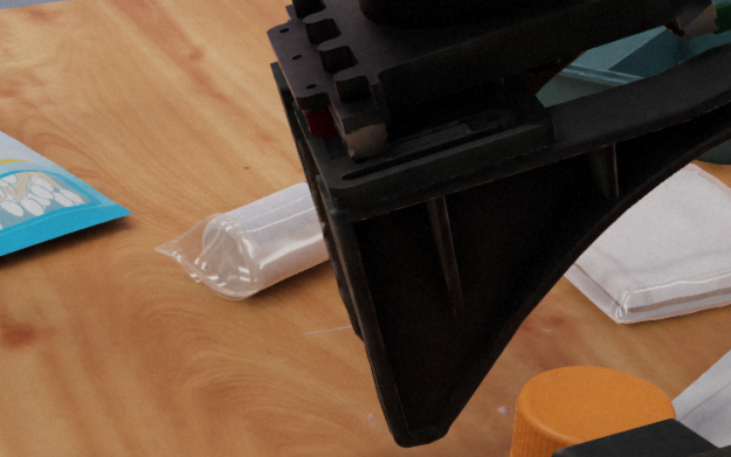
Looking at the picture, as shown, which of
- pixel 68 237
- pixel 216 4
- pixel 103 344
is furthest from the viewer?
pixel 216 4

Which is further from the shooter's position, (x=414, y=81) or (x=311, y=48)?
(x=311, y=48)

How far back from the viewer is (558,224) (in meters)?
0.368

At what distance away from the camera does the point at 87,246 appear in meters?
0.581

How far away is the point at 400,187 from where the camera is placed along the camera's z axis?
0.333m

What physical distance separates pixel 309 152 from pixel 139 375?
0.399ft

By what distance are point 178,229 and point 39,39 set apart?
0.238 meters

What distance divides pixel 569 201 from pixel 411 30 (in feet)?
0.180

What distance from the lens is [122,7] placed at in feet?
2.738

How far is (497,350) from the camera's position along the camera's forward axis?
378 mm

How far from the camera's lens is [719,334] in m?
0.519

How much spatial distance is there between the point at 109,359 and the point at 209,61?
0.279m

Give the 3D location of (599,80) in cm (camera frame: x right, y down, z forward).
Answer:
(9.7, -6.1, 65.0)

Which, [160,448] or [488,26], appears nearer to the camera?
[488,26]

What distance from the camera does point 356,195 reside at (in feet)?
1.088

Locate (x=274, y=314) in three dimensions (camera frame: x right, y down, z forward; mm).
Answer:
(-31, 29, 533)

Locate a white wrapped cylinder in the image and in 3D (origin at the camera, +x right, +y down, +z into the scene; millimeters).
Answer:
(260,239), at (-36, 4, 534)

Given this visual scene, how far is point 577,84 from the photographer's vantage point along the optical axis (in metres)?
0.660
